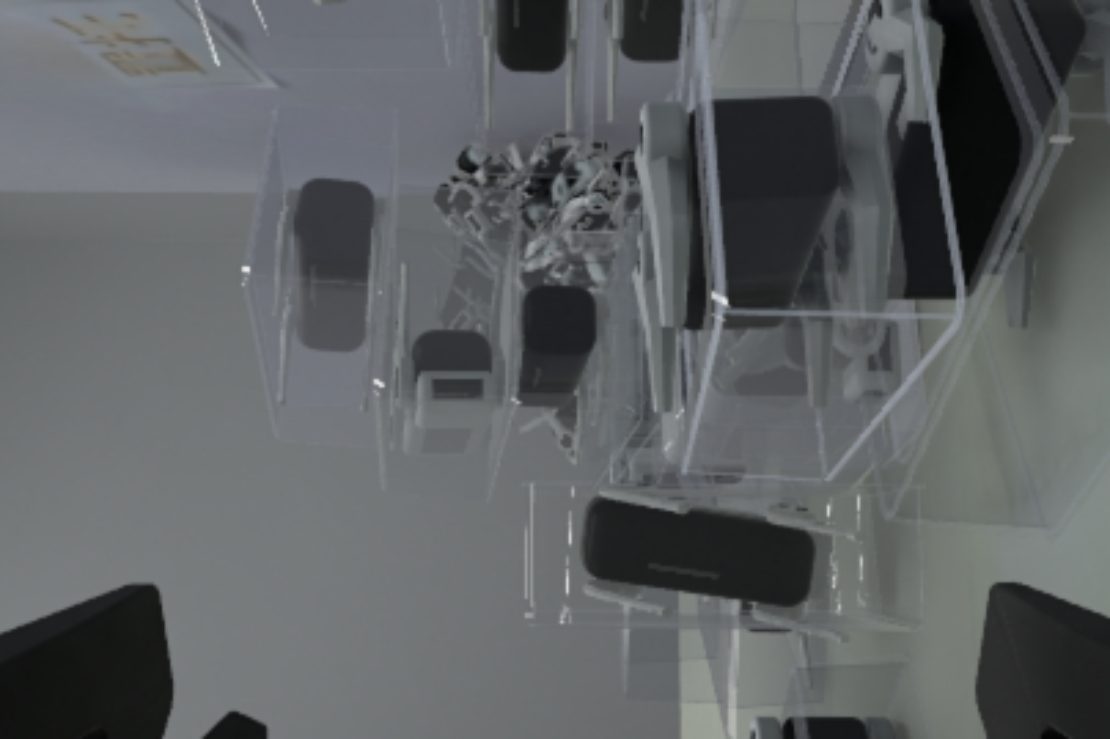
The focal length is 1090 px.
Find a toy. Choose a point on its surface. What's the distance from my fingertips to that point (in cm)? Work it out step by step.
Where the fingertips would meet: at (574, 638), depth ~ 11.1 cm
Toy: at (803, 564), depth ~ 43.7 cm
Forward = object depth - fingertip depth = 43.7 - 11.1 = 32.6 cm
Right of the fingertips ~ 9.1 cm
Down from the fingertips ~ 6.9 cm
Straight-line distance = sqrt(forward**2 + right**2 + down**2) = sqrt(32.6**2 + 9.1**2 + 6.9**2) = 34.5 cm
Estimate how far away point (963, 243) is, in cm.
32.5
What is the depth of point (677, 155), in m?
0.27
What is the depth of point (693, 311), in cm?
34.3
